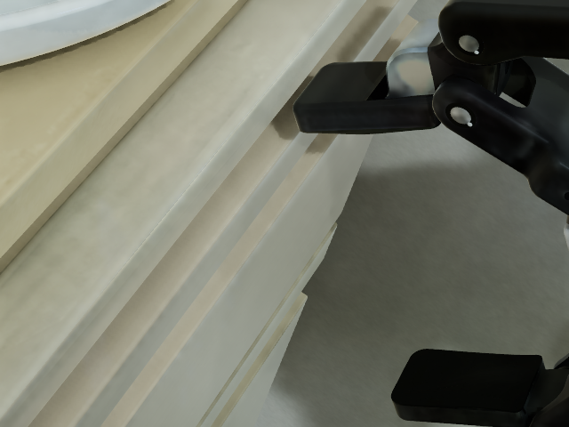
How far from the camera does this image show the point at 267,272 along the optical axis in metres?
0.46

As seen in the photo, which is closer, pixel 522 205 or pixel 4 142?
pixel 4 142

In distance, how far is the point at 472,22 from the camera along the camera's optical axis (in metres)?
0.32

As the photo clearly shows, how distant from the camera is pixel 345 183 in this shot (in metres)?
0.54

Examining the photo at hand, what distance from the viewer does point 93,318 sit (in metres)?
0.30

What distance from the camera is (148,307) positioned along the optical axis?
339mm

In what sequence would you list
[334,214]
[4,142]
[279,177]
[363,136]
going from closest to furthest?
1. [4,142]
2. [279,177]
3. [363,136]
4. [334,214]

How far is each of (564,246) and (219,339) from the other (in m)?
0.27

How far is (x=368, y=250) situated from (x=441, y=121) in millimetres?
381

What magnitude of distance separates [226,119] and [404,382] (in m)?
0.11

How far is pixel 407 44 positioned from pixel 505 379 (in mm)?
104

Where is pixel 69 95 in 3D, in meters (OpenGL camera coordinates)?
(-0.040, 0.022, -0.289)

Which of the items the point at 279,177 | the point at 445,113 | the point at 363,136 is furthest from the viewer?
the point at 363,136

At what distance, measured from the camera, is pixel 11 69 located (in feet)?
0.95

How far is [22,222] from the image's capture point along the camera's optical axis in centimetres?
28.3

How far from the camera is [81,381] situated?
12.63 inches

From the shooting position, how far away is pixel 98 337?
1.034 feet

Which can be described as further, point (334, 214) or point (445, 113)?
point (334, 214)

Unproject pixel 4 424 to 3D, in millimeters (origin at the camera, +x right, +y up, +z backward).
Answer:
(-51, -38, -279)

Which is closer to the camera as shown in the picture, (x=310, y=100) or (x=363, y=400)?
(x=310, y=100)

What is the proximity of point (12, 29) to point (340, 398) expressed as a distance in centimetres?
54.0

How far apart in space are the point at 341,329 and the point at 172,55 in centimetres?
44.9

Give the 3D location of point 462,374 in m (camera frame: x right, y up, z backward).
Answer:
(0.047, -0.043, -0.409)
